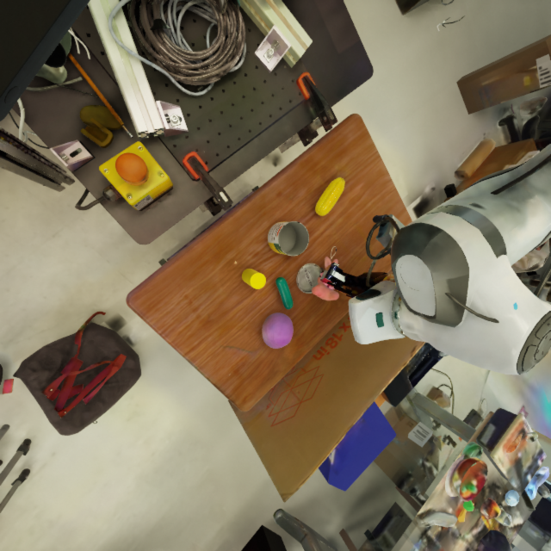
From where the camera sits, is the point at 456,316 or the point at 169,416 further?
the point at 169,416

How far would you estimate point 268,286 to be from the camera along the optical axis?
58.6 cm

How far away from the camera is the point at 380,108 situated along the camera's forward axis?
1508 mm

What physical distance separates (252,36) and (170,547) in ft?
6.799

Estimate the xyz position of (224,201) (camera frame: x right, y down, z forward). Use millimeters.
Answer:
(-88, -126, 491)

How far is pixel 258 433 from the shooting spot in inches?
23.66

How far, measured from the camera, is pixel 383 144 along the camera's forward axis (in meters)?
1.548

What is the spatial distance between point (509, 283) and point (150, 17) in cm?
57.2

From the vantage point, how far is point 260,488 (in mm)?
1589

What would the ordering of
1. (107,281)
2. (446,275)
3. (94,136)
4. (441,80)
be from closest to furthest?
(446,275)
(94,136)
(107,281)
(441,80)

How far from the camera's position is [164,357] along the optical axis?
1.280 metres

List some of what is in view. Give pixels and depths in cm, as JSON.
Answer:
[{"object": "yellow emergency stop box", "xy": [133, 169], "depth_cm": 38.2}, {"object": "grey bag", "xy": [76, 384], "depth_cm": 94.1}, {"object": "coiled grey cable", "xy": [182, 7], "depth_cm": 44.4}, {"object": "green cucumber toy", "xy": [281, 287], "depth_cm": 57.5}, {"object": "clamp", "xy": [327, 119], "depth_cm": 54.5}]

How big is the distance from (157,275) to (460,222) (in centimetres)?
45.1

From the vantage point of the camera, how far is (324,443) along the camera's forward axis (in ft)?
1.703

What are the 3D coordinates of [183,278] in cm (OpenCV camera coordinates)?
(-16.7, 0.5, 52.0)

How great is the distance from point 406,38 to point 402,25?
0.205 feet

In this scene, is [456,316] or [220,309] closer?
[456,316]

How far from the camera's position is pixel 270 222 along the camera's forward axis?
567 millimetres
